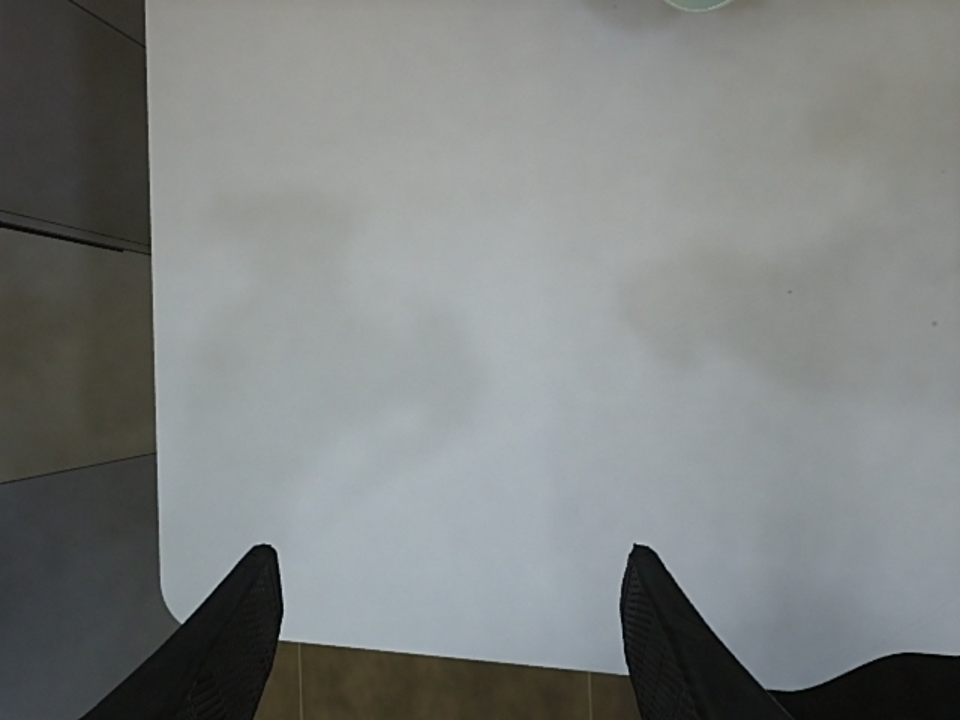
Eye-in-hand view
Point [735, 237] lies ahead of the gripper tips, along the gripper axis, by 199mm.
The sideways correction needed to align the end effector with point [782, 35] is 162mm to the right.
Seen from the wrist camera, point [735, 237] sits off the gripper axis vertically, at 28mm up.
In my own camera frame, to point at point [782, 35] I have to go up.
The separation between the fingertips and point [227, 369] measures 299mm.
Relative to the jaws, the side-to-side position of point [735, 237] is 141mm to the right.
